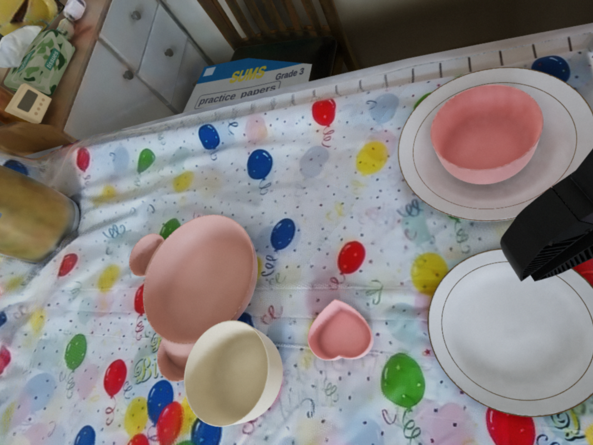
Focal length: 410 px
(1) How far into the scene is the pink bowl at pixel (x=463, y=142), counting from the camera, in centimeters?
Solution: 47.9 cm
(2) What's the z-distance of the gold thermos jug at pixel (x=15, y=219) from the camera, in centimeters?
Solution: 64.9 cm
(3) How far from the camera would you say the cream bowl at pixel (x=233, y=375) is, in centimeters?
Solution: 48.7 cm
